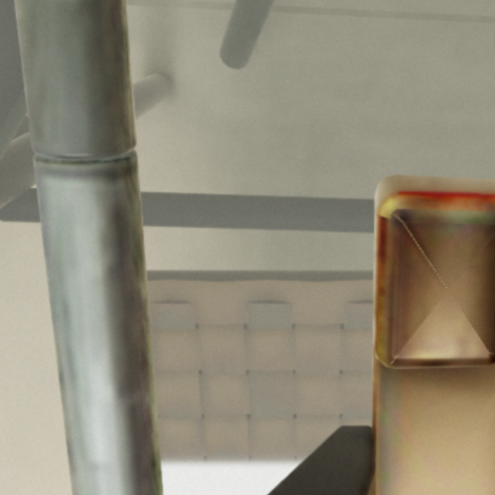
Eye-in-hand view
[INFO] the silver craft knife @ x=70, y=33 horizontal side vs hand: Left
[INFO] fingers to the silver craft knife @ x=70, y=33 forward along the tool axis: 1.1 centimetres
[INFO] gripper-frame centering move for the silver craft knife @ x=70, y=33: 4.1 centimetres left, then 5.0 centimetres up
